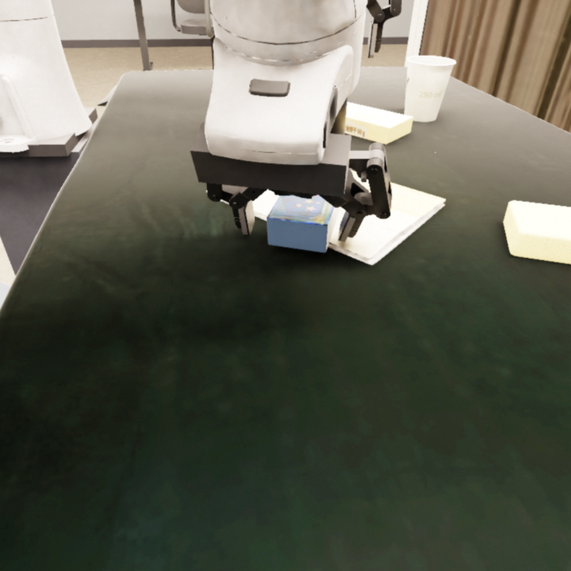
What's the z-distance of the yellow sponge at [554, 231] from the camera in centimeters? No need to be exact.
41 cm
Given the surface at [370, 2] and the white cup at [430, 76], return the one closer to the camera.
the surface at [370, 2]
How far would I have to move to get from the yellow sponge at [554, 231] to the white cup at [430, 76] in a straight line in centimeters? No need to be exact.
40 cm
